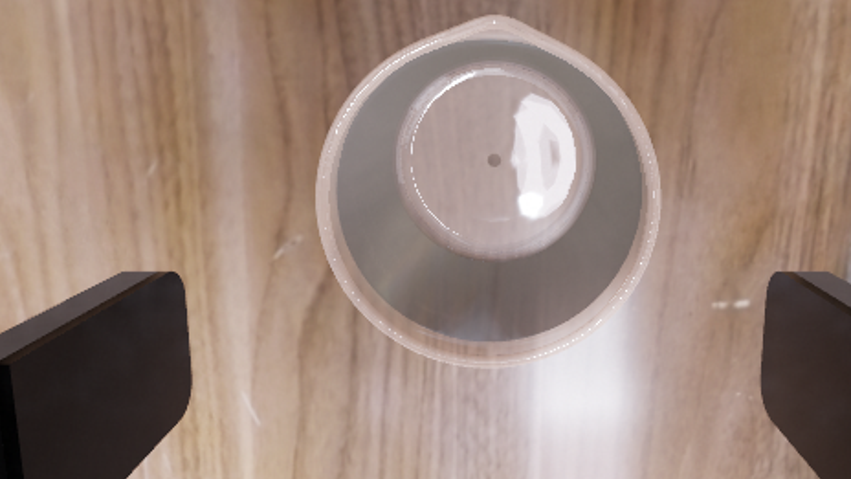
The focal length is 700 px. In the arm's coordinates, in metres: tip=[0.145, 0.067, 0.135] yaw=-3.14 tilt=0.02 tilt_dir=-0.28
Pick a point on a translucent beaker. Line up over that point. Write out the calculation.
Translucent beaker: at (519, 140)
Where the gripper would land: (492, 196)
Gap right in the image ≈ 0.009 m
Gap up in the image ≈ 0.019 m
Image right, in the arm's axes = (cos(yaw), sin(yaw)) = (cos(-3.14), sin(-3.14)) = (-1.000, -0.002)
Image up, in the arm's axes = (-sin(yaw), cos(yaw)) = (0.002, -1.000)
Move = gap right × image right + gap up × image up = 0.009 × (-1.000, -0.002) + 0.019 × (0.002, -1.000) = (-0.009, -0.019) m
New position = tip + move = (0.145, 0.067) + (-0.009, -0.019) = (0.136, 0.048) m
Distance to move = √((-0.009)² + (-0.019)²) = 0.021 m
Already lined up (within 0.02 m)? 0.021 ≥ 0.02, so no
